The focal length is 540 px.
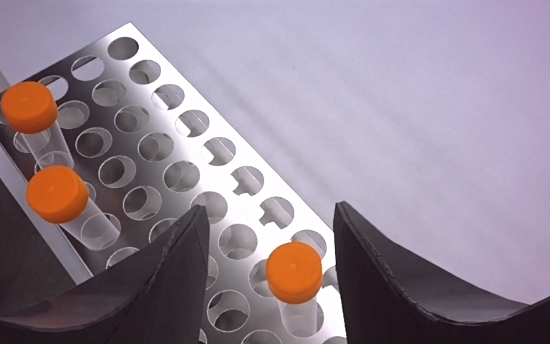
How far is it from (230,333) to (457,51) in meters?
0.292

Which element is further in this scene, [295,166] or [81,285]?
[295,166]

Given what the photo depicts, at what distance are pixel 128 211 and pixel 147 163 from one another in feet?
0.212

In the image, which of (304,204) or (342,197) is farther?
(342,197)

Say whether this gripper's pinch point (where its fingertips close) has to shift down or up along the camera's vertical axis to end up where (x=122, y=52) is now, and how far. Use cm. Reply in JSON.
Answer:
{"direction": "up", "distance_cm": 8.3}

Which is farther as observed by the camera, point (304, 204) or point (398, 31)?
point (398, 31)

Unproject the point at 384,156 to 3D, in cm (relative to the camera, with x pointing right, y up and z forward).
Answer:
(7.5, 1.1, 37.1)

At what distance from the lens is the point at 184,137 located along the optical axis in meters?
0.287

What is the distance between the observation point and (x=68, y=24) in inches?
16.94

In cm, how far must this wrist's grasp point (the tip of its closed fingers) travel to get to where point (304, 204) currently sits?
12.5

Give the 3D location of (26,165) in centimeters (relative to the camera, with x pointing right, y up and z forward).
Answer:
(-12.8, 0.3, 27.7)

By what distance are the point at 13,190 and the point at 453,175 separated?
0.293 m

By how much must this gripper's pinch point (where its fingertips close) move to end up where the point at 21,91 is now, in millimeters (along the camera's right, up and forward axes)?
(-106, 41, 86)

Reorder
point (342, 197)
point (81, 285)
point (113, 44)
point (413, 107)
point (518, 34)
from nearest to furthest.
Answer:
point (81, 285), point (113, 44), point (342, 197), point (413, 107), point (518, 34)

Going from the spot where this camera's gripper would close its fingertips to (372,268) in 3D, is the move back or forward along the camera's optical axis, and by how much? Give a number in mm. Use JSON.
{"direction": "back", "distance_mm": 46}

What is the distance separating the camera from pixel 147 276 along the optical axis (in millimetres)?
92

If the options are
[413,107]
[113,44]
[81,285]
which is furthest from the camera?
[413,107]

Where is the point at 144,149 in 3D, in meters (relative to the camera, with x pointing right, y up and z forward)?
(-0.086, 0.015, 0.354)

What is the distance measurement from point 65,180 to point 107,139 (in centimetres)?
11.8

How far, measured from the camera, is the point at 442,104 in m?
0.393

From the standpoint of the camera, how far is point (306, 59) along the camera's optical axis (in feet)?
1.358

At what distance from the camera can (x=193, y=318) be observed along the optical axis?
0.418 ft

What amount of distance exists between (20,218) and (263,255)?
0.972m

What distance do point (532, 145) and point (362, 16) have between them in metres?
0.164

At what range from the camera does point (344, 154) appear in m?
0.371

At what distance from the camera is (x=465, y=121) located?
38.5cm

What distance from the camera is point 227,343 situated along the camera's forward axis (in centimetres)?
23.3
